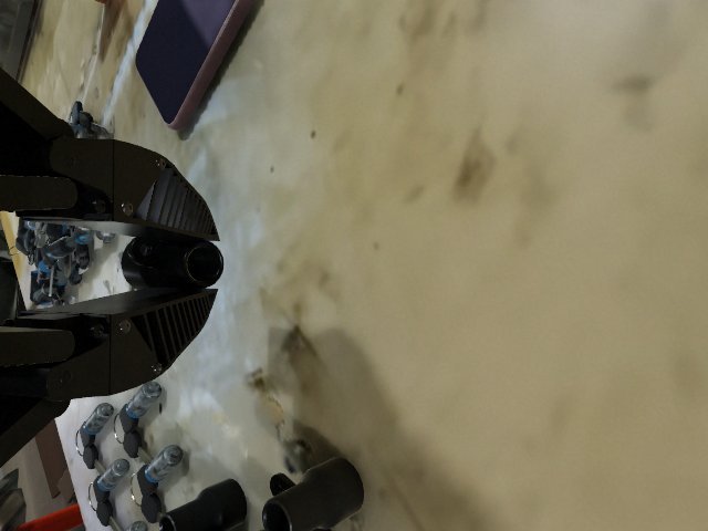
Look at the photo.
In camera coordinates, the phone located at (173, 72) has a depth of two hundred ninety-six millimetres.
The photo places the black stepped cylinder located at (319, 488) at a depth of one hundred ninety-five millimetres.
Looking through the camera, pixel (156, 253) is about one hundred seventy-four millimetres away.
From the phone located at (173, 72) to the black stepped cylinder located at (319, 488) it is two hundred sixty-six millimetres.
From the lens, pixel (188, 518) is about two hundred thirty-nine millimetres away.
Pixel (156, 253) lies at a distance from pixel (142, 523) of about two hundred fifty-nine millimetres.
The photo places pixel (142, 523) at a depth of three hundred twenty-eight millimetres.
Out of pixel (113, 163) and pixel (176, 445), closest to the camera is pixel (113, 163).
